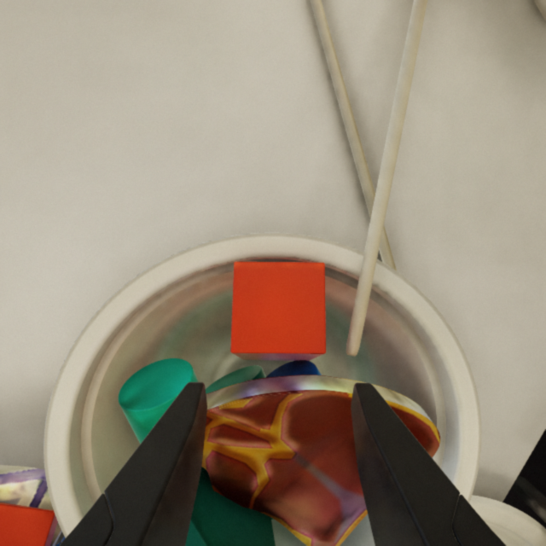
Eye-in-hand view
Which one's nearer, the red block located at (275, 291) or pixel (165, 36)?
=> That's the red block located at (275, 291).
Less than 300 millimetres between the lens and the wooden stick located at (357, 143)?
=> Yes
Depth estimate for pixel (45, 527), please. Report lengths in mm.
=> 160 millimetres, roughly.
